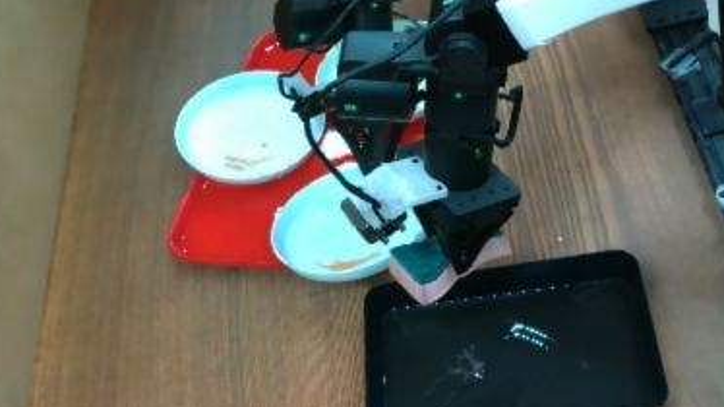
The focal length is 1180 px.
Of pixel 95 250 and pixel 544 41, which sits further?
pixel 95 250

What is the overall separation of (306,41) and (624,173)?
0.366 metres

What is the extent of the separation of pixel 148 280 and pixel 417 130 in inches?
14.05

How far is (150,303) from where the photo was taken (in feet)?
4.284

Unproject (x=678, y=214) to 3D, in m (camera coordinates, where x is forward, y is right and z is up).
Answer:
(1.229, 0.320, -0.010)

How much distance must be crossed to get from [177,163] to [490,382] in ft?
1.719

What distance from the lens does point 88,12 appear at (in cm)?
173.1

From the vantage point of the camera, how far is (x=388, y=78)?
92.9 cm

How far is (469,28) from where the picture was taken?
0.861m

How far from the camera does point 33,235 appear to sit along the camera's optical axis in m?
1.357

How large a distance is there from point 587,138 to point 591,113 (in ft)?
0.131

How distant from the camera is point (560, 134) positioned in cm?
134.2

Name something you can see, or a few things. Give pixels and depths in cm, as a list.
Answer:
- black tray (573, 314): 116.3 cm

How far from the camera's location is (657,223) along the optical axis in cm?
122.7

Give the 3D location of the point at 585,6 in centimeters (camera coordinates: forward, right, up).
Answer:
(84.5, 15.8, 13.9)

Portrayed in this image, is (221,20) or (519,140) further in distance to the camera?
(221,20)

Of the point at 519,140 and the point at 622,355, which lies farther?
the point at 519,140

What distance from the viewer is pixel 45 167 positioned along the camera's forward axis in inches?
56.54
